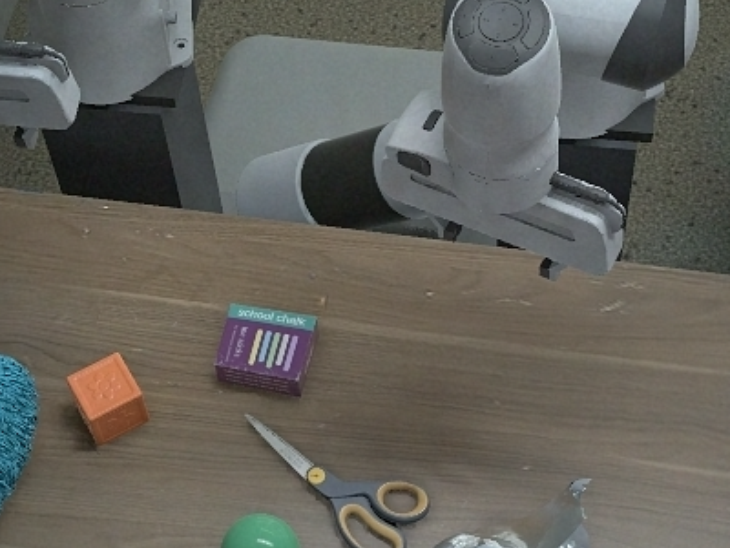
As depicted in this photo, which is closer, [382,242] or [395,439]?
[395,439]

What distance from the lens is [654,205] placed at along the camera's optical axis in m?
2.83

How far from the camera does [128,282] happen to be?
1.78 metres

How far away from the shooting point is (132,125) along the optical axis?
1.92m

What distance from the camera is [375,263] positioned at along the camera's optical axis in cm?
178.2

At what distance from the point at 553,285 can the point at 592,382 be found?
0.11 meters

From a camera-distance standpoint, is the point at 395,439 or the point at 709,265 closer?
the point at 395,439

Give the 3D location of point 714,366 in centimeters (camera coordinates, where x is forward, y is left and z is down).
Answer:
(170.4, -33.0, 8.7)

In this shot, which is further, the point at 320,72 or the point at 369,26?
the point at 369,26

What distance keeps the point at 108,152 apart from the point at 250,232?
25.0cm

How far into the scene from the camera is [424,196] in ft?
4.77

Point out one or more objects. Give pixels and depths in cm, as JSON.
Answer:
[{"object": "orange block", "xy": [110, 393], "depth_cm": 165.4}]

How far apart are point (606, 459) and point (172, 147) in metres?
0.62

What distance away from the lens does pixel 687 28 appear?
1.31 m

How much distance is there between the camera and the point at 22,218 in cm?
183.0

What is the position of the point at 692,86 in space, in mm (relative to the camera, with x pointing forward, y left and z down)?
(2955, -538, -308)

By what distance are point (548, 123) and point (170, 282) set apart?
0.59 metres

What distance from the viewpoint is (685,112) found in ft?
9.61
